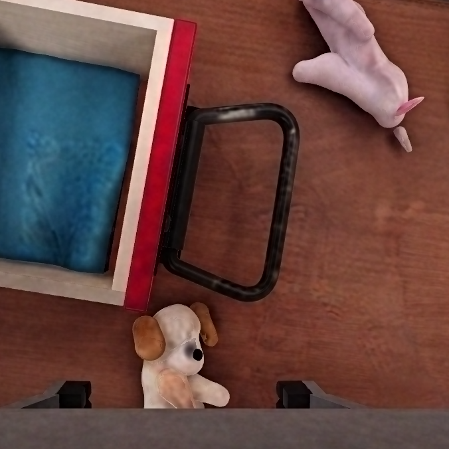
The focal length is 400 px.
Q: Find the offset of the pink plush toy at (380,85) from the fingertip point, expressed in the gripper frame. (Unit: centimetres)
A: right: 10.9 cm, then up: 15.0 cm, then forward: 5.8 cm
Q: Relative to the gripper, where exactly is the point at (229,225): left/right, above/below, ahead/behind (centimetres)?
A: right: 2.9 cm, then up: 7.4 cm, then forward: 7.5 cm
